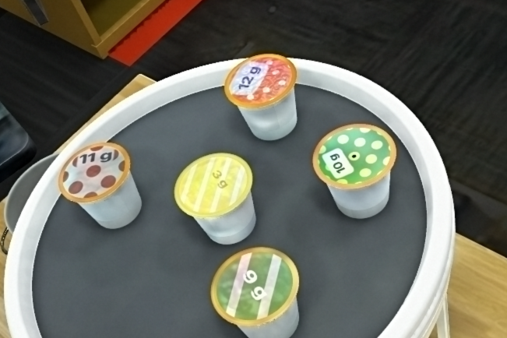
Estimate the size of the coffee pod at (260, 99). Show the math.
Real span ≈ 5.8 cm
Opposite edges: (260, 54), (260, 138)
Span in pixels = 138 - 54 = 84 px
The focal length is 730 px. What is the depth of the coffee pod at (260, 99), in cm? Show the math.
Distance = focal length * real span / span in pixels = 730 * 5.8 / 84 = 50.4 cm
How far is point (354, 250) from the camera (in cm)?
45.8
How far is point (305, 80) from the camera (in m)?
0.545
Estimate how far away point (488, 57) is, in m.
1.785
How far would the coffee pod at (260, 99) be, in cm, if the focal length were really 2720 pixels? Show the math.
Distance = focal length * real span / span in pixels = 2720 * 5.8 / 84 = 187.8 cm
